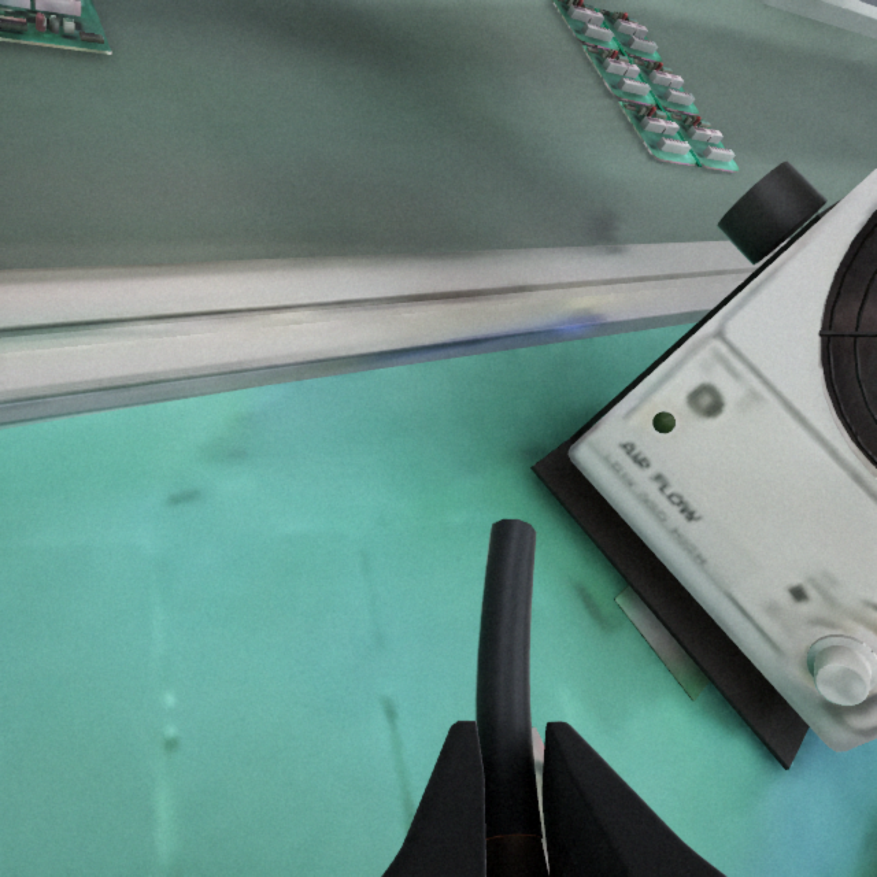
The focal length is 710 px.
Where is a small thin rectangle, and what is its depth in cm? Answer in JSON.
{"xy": [631, 603], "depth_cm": 28.9}
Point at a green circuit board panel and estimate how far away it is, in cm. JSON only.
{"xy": [684, 139], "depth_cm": 55.5}
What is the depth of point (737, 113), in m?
0.644
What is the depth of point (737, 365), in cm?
23.6
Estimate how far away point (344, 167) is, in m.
0.364
